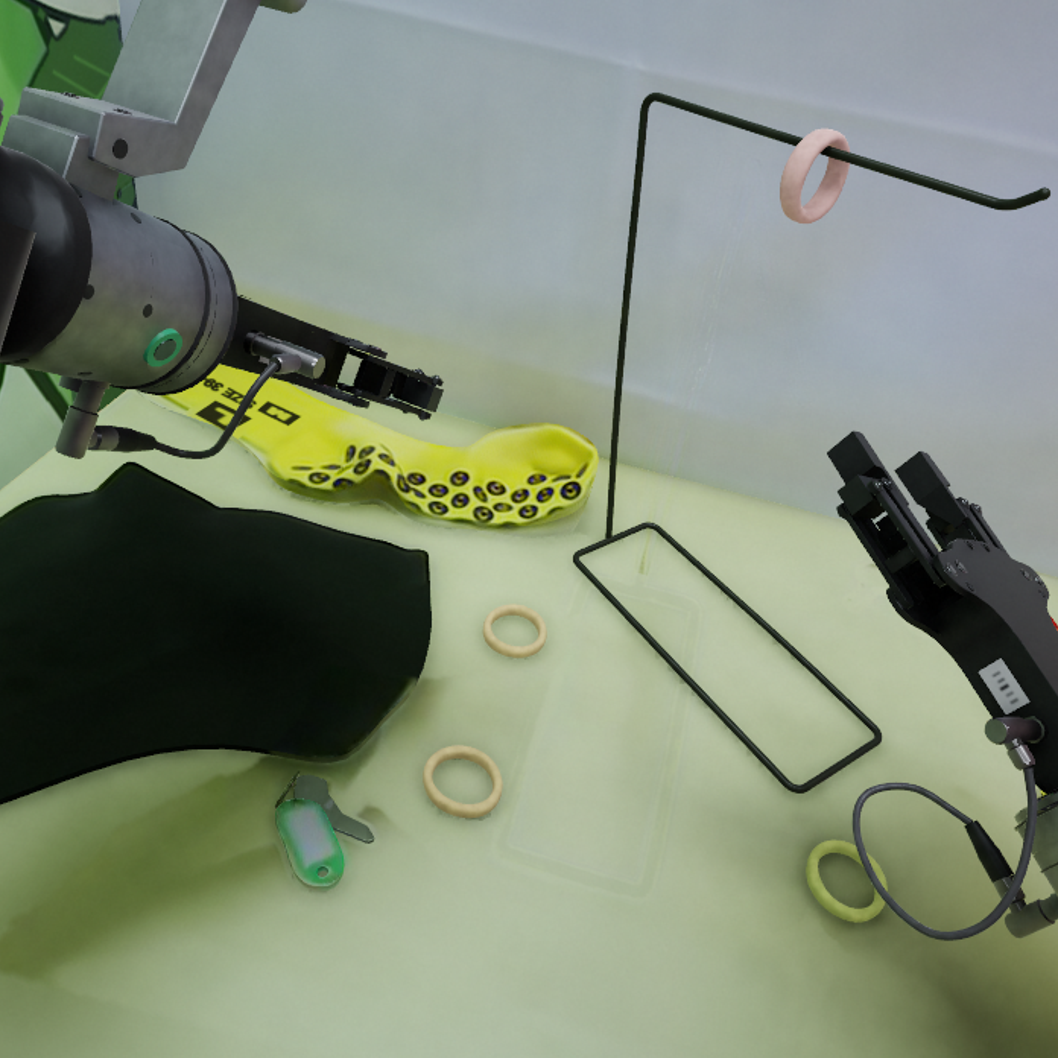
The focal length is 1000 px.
### Which is more close to camera, the black wire rack located at (579,554) or the green key tag located at (310,844)?
the green key tag

### From this photo, how wide is the beige ring located at (432,789)?
41 mm

